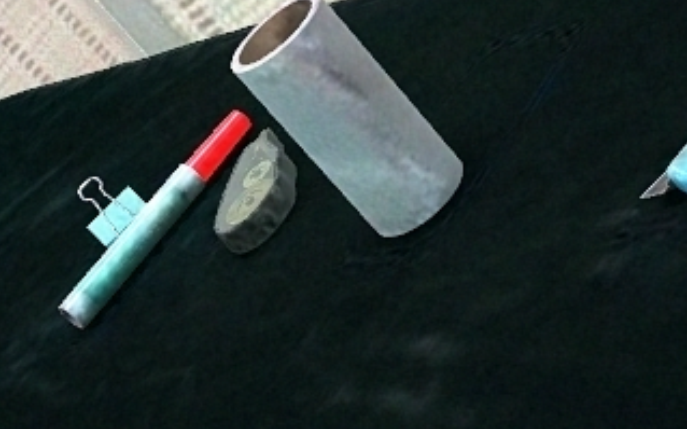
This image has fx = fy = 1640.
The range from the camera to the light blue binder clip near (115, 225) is 90.1 cm.
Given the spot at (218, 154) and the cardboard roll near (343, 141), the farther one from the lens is the spot at (218, 154).
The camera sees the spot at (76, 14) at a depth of 169.4 cm.
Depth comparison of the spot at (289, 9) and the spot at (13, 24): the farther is the spot at (13, 24).
